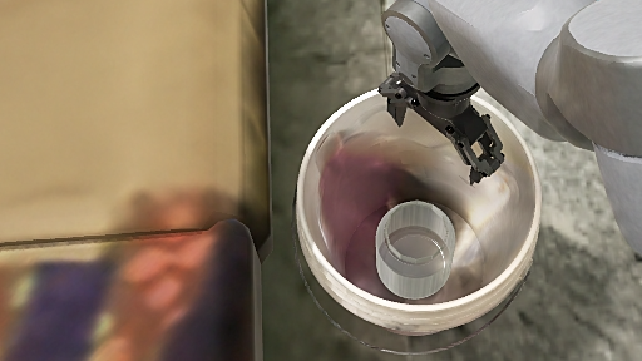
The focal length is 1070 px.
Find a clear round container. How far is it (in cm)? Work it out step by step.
Pixel: (415, 271)
Edges: (376, 250), (455, 250)
Apparent size = 455 - 376 = 79 px
Physical size ≈ 9.0 cm
Depth = focal length · physical size / apparent size = 1070 · 9.0 / 79 = 121.9 cm
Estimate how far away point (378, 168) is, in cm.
127.0
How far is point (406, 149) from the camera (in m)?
1.253
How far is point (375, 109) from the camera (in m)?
1.164
